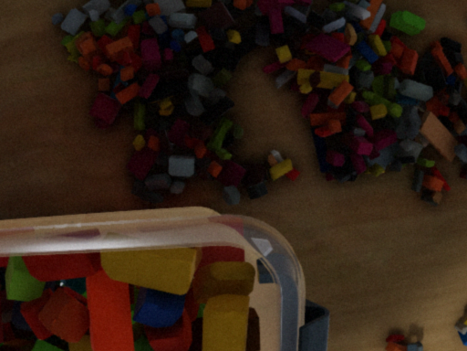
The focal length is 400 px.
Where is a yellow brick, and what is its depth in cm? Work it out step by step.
Position in the image: (223, 323)
Edges: (202, 336), (246, 340)
Span in pixels = sqrt((246 - 202)**2 + (340 - 336)**2) = 44 px
Actual span ~ 2.0 cm
Depth = focal length * actual span / span in pixels = 400 * 2.0 / 44 = 18.2 cm
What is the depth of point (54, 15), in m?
0.24
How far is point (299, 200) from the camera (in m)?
0.28
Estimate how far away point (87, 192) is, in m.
0.28
